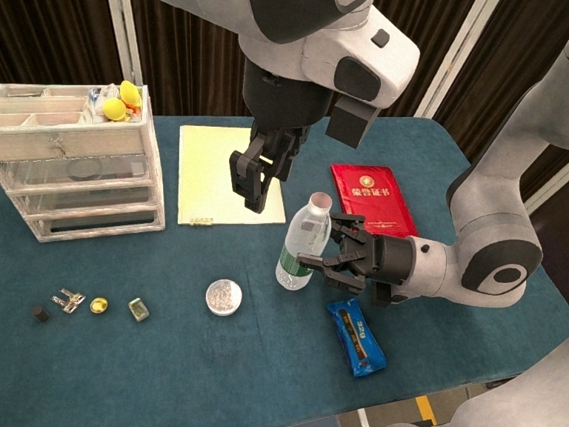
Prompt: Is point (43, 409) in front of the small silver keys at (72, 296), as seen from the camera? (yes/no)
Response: Yes.

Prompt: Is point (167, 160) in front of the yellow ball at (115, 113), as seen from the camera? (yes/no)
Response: No.

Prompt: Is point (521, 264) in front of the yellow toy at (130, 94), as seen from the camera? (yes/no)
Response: Yes.

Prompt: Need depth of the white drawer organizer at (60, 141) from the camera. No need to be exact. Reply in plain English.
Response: Somewhere near 0.48 m.

